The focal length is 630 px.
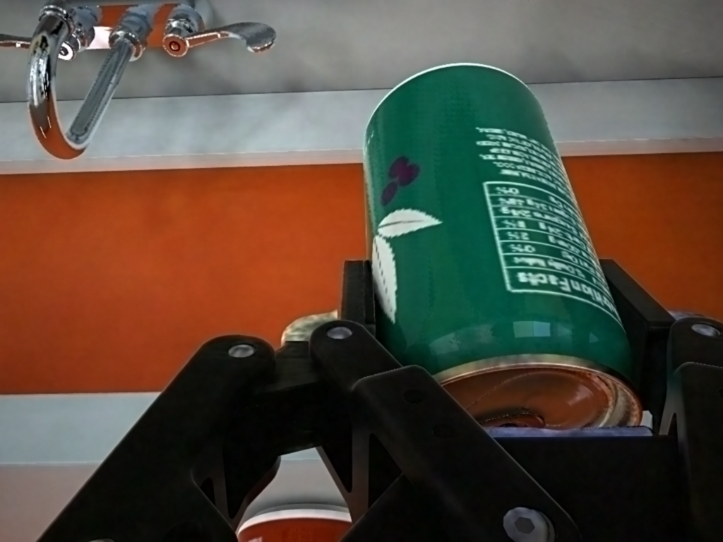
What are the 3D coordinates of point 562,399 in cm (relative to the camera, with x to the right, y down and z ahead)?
(4.0, 2.6, 12.6)

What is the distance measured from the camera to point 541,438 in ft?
0.312

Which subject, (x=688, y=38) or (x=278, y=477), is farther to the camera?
(x=688, y=38)

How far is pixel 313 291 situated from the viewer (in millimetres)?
515

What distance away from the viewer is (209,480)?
9.6 centimetres

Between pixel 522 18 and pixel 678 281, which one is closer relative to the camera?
pixel 678 281

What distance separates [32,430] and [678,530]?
0.204 meters

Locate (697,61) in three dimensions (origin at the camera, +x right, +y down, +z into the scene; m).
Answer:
(0.350, -0.218, 0.657)

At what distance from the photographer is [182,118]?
659 millimetres

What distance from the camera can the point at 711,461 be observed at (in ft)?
0.260

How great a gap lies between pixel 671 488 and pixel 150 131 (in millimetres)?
642

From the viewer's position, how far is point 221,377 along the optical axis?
0.105 metres

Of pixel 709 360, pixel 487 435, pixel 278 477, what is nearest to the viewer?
pixel 487 435

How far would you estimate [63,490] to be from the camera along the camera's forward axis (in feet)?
0.734

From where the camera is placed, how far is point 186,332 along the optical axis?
49.2cm

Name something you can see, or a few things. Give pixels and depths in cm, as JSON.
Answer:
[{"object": "faucet handle", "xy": [256, 41], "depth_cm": 53.5}, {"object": "faucet spout", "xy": [42, 112], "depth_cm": 42.0}]

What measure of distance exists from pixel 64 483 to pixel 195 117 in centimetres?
50.5

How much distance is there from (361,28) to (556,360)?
0.580m
